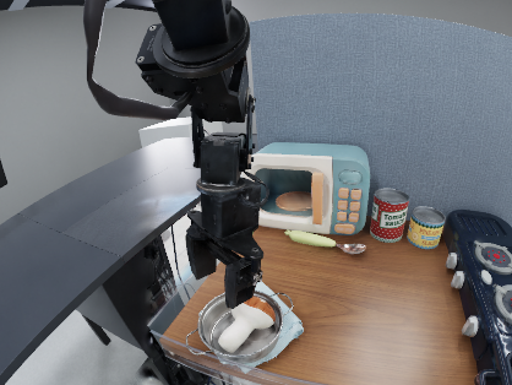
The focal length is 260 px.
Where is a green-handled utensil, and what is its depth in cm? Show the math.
Pixel: (295, 234)
Opposite edges: (285, 233), (363, 250)
Apparent span = √((363 − 285)² + (250 − 233)²) = 80 px
Actual span ≈ 14.6 cm
Depth = focal length × actual span / apparent span = 260 × 14.6 / 80 = 47.5 cm
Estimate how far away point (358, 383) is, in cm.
24.3
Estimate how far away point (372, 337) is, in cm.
29.5
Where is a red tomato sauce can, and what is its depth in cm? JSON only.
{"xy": [390, 211], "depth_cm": 43.7}
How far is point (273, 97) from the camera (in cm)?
50.6
